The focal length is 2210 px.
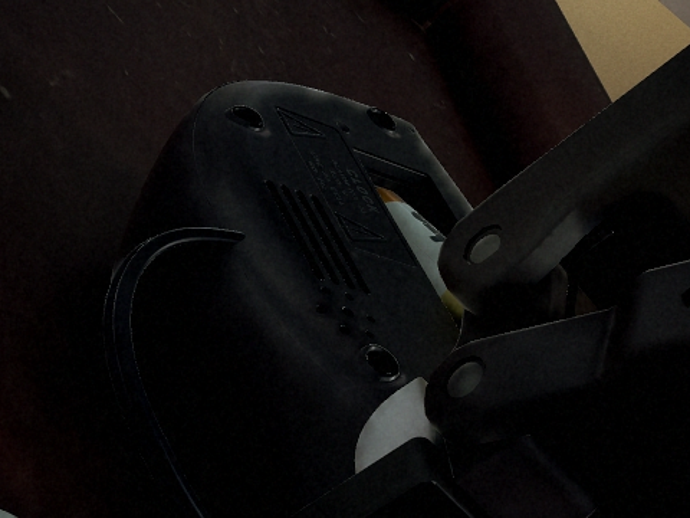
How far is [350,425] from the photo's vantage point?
0.30 metres

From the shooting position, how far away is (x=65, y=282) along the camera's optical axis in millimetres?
347

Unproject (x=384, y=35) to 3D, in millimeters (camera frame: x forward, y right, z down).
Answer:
(588, 10, -59)

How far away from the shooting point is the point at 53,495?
0.30 metres

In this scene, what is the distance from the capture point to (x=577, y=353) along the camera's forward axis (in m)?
0.23

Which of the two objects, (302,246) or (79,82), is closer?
(302,246)

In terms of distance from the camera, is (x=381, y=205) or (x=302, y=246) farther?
(x=381, y=205)

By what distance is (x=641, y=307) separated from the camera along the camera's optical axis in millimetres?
218

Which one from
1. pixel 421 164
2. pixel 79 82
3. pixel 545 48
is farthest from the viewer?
pixel 545 48

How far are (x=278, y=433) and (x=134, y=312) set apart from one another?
0.04 meters

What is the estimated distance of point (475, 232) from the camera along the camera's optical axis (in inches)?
9.84

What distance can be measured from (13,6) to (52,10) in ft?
0.05

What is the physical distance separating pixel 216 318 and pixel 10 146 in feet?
0.23

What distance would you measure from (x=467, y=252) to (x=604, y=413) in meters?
0.03

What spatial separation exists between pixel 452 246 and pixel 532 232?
0.01 meters

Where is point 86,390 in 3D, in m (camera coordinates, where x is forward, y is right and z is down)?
(0.327, -0.038, 0.019)

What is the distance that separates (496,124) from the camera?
58.0cm

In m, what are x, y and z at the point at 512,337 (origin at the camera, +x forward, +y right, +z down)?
(0.233, 0.018, 0.008)

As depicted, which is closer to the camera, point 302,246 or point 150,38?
point 302,246

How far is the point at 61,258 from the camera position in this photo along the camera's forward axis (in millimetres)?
352

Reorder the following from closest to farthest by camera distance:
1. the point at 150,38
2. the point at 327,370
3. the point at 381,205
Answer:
the point at 327,370, the point at 381,205, the point at 150,38

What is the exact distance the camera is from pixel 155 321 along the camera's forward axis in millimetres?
328
